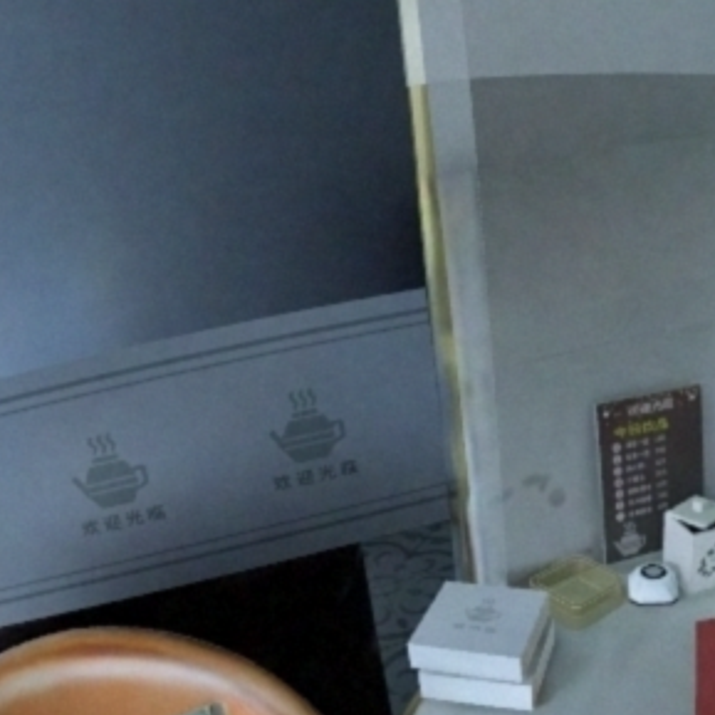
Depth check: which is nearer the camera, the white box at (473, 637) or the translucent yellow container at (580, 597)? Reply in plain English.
The white box is the nearer one.
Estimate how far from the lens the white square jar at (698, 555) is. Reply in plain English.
That's 817 millimetres.
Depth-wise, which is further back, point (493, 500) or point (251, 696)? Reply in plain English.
Point (493, 500) is the farther one.
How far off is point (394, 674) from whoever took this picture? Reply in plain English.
Close to 1839 millimetres.
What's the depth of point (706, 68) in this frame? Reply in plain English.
It's roughly 815 millimetres from the lens.
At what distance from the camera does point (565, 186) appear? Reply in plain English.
It's roughly 816 millimetres from the lens.
